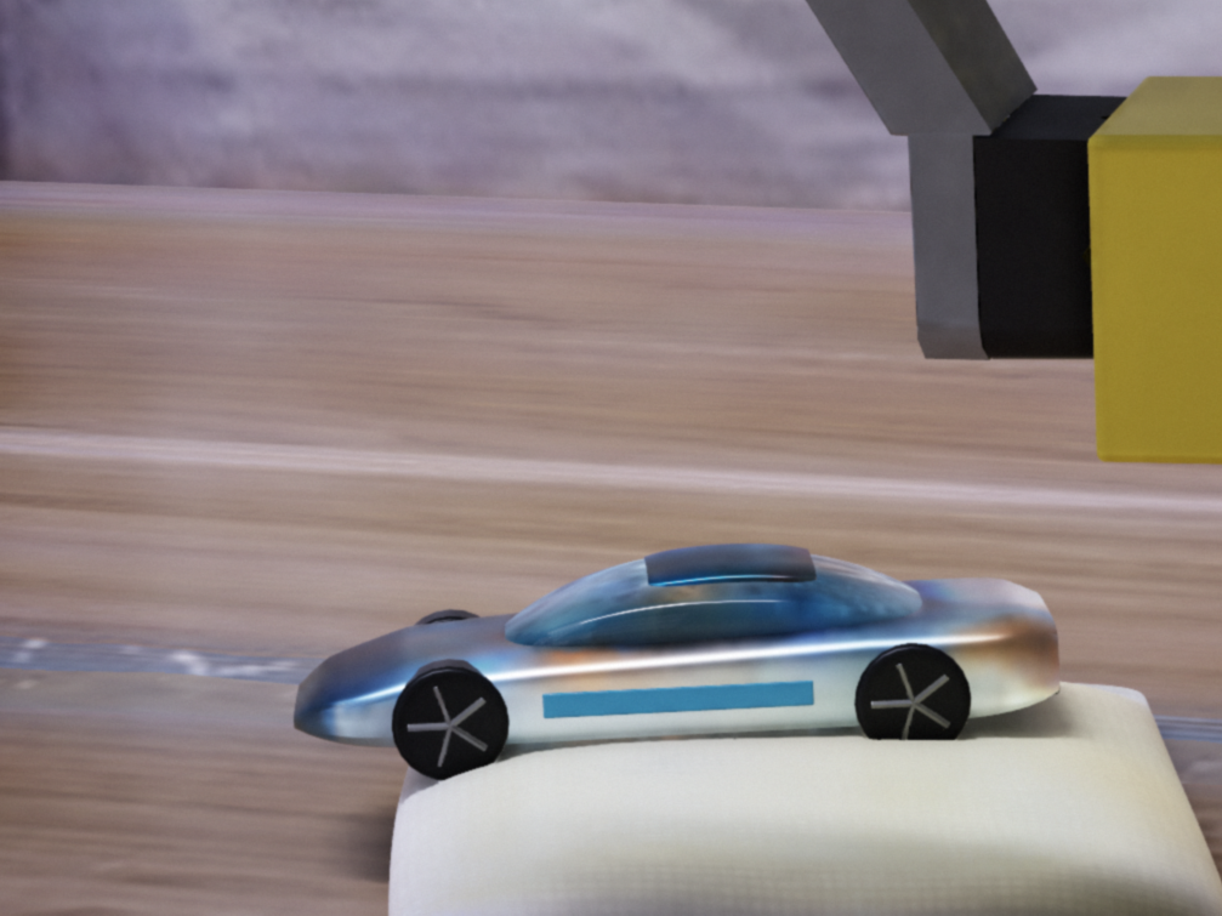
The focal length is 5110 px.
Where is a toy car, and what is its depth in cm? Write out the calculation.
Position in the image: (721, 633)
Edges: (298, 685), (1055, 624)
Apparent size = √((1055 - 298)² + (685 - 624)²) = 759 px
Physical size ≈ 7.6 cm
Distance = focal length · physical size / apparent size = 5110 · 7.6 / 759 = 51.2 cm
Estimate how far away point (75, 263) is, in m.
0.821
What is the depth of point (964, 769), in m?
0.493
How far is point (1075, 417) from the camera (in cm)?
69.1
